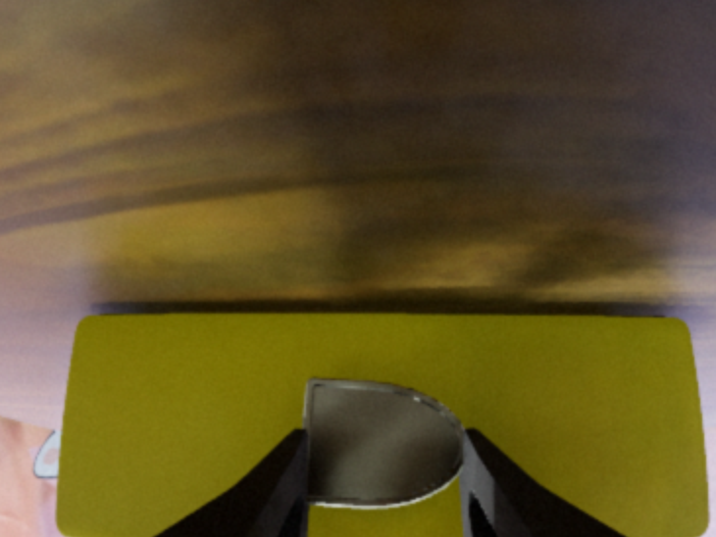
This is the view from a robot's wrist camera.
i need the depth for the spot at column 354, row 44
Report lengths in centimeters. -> 5.8cm
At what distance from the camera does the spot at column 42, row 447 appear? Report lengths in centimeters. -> 52.0cm
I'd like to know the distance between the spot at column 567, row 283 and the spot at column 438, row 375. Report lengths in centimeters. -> 4.0cm
